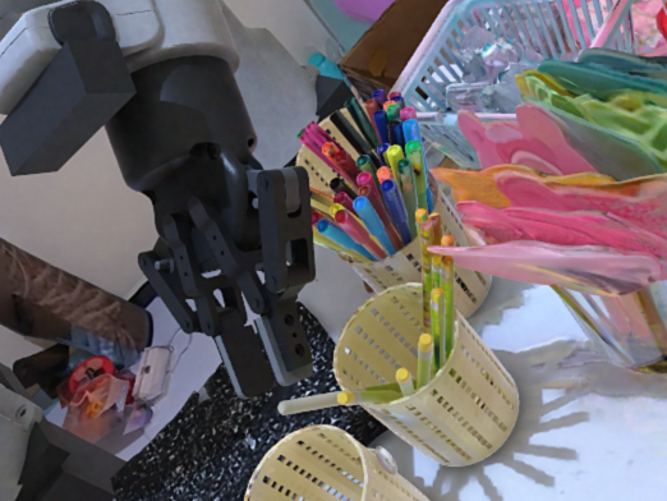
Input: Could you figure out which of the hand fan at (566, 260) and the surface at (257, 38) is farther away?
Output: The surface at (257, 38).
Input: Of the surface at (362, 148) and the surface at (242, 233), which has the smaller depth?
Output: The surface at (242, 233).
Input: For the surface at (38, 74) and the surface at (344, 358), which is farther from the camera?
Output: The surface at (344, 358).
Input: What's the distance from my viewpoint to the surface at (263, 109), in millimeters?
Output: 741 mm.
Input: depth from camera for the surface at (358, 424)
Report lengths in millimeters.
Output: 544 mm.
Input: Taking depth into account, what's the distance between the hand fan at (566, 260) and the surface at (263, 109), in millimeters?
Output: 445 mm.
